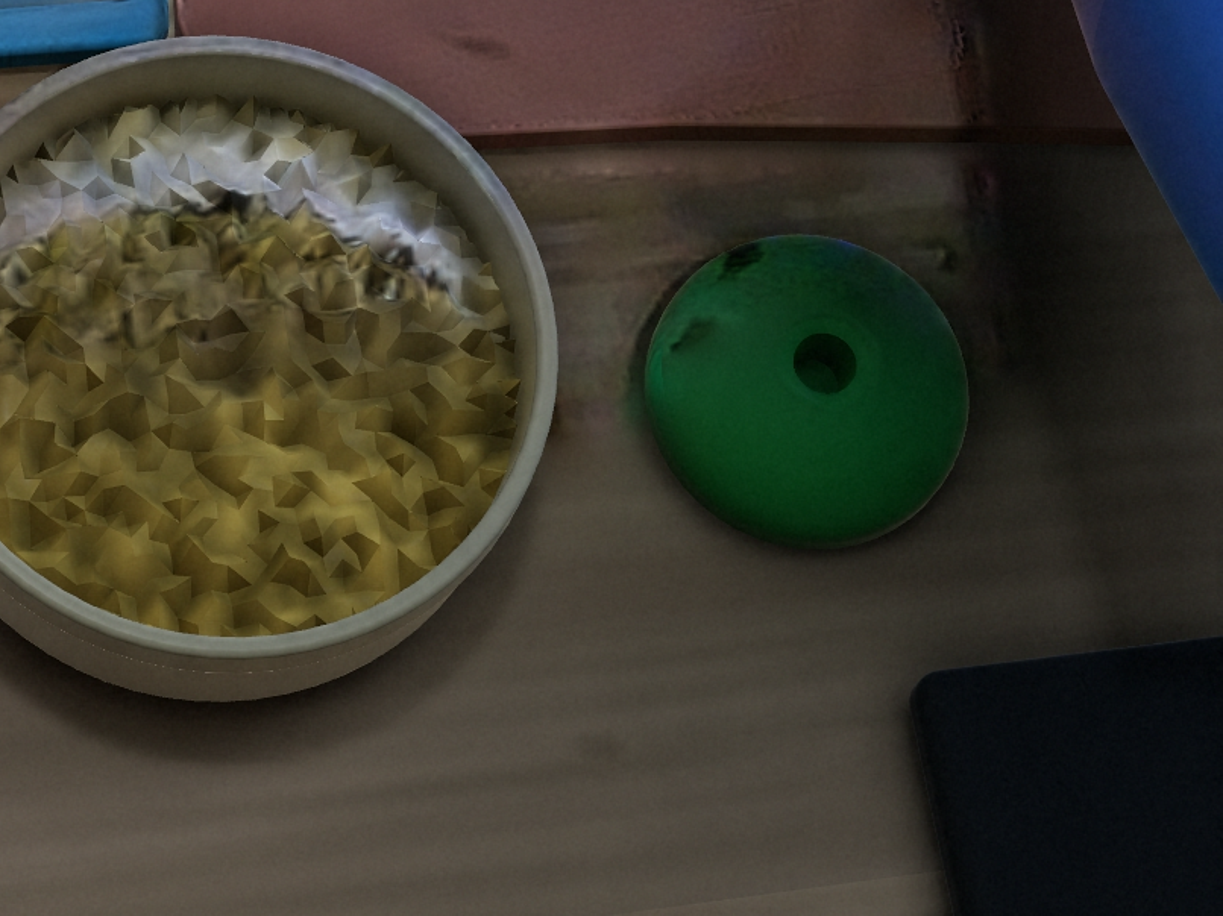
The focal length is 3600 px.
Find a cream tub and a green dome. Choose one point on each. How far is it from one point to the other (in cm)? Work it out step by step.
Cream tub: at (289, 472), depth ~ 38.2 cm
Green dome: at (848, 446), depth ~ 39.7 cm
Offset across the image ~ 6.1 cm
Depth offset = 39.7 - 38.2 = 1.5 cm
Straight-line distance = sqrt(offset across the image**2 + depth offset**2) = sqrt(6.1**2 + 1.5**2) = 6.3 cm
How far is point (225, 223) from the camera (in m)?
0.39
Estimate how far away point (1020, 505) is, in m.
0.41
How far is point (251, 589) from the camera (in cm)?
37.6
